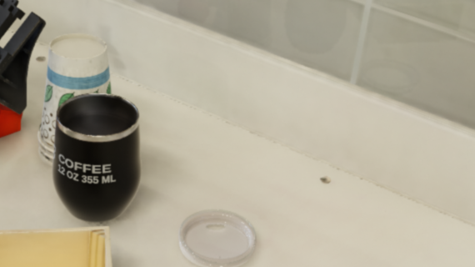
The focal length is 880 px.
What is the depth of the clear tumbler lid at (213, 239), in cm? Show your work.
Real size ≈ 7.8 cm
Endpoints: (179, 239), (256, 239)
Size in pixels = 256 - 179 = 77 px
Distance from the camera = focal length × real size / size in pixels = 880 × 7.8 / 77 = 89.1 cm
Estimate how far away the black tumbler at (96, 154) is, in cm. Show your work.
Real size ≈ 13.2 cm
Endpoints: (96, 92), (96, 222)
Size in pixels = 222 - 92 = 130 px
Distance from the camera = focal length × real size / size in pixels = 880 × 13.2 / 130 = 89.4 cm
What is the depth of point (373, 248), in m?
0.916
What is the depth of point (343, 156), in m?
1.027
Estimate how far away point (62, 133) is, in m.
0.838
